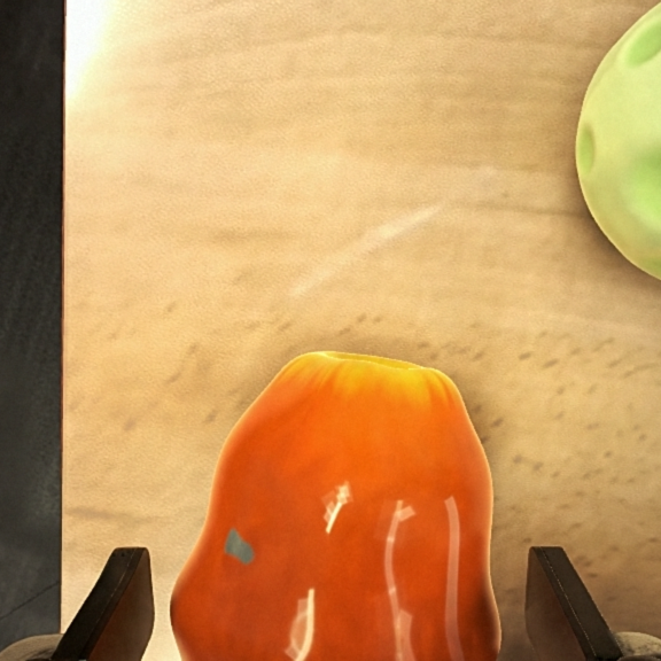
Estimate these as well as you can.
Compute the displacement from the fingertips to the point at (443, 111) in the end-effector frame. 27 mm right, 106 mm up, 32 mm forward
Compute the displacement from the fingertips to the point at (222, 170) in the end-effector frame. 30 mm left, 92 mm up, 32 mm forward
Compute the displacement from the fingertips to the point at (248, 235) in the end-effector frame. 24 mm left, 75 mm up, 32 mm forward
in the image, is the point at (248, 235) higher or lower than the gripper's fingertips higher
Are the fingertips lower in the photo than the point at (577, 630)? no
